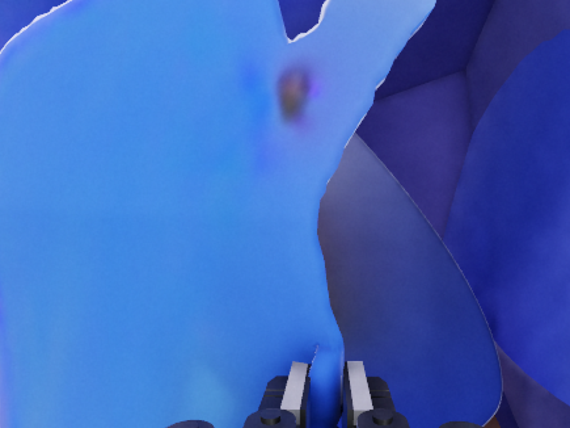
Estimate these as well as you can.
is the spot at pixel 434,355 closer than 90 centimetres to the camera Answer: Yes
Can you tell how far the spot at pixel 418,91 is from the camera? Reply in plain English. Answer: Estimated at 100 centimetres.
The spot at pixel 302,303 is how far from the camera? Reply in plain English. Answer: It's about 15 centimetres away.
